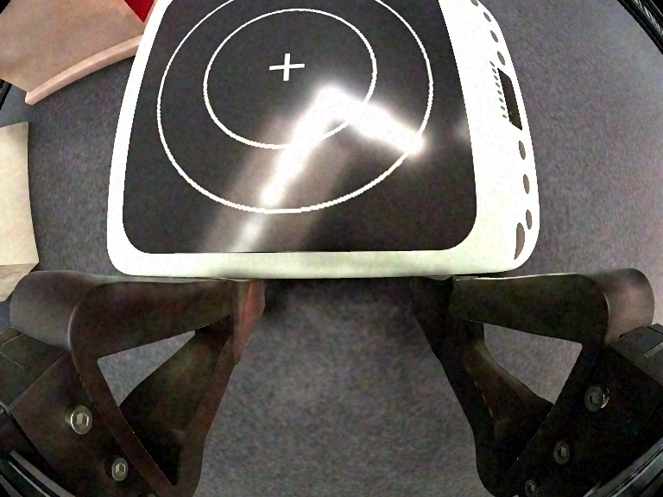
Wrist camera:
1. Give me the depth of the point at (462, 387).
6.0 centimeters.
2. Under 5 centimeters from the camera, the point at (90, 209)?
no
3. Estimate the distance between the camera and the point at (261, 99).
It's about 8.1 centimeters away.
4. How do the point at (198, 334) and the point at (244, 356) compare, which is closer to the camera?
The point at (198, 334) is nearer the lens.
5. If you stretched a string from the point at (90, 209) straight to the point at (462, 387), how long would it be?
Close to 18.7 centimeters.
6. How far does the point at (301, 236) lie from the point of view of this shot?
Somewhere near 8.2 centimeters.
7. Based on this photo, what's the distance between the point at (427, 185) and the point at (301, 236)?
4.2 centimeters
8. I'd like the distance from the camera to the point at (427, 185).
8.2 centimeters, roughly.
